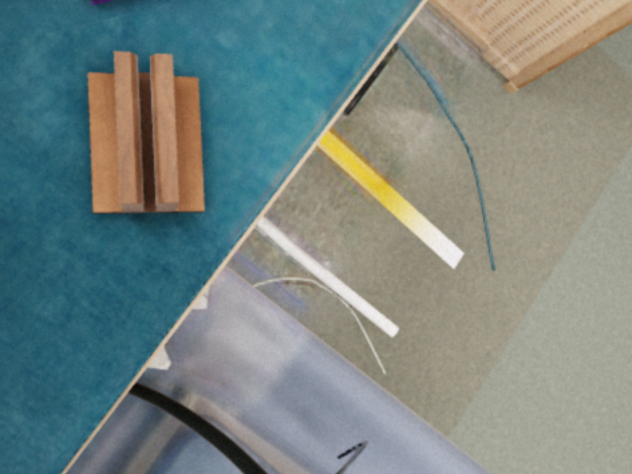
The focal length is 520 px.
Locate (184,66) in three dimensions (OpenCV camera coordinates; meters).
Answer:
(-0.090, -0.114, 0.355)

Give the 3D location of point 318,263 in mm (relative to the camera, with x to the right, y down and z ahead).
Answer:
(0, 60, 1128)

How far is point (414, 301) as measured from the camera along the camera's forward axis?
3.954 ft

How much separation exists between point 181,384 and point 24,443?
16.35 inches

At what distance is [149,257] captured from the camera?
33.3 cm

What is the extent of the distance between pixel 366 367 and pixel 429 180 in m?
0.46

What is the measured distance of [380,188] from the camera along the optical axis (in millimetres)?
1213

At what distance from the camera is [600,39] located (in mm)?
1098

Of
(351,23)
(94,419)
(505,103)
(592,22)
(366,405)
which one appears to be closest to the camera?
(94,419)

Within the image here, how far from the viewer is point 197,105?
349mm

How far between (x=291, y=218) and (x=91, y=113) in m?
0.82

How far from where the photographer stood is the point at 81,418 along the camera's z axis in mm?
308

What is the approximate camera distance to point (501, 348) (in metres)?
1.26

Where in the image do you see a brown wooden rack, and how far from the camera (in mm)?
(126, 176), 300 mm

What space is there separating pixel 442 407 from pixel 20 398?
3.451 feet

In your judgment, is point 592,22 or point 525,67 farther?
point 525,67

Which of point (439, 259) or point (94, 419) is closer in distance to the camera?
point (94, 419)

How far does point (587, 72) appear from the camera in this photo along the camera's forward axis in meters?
1.43
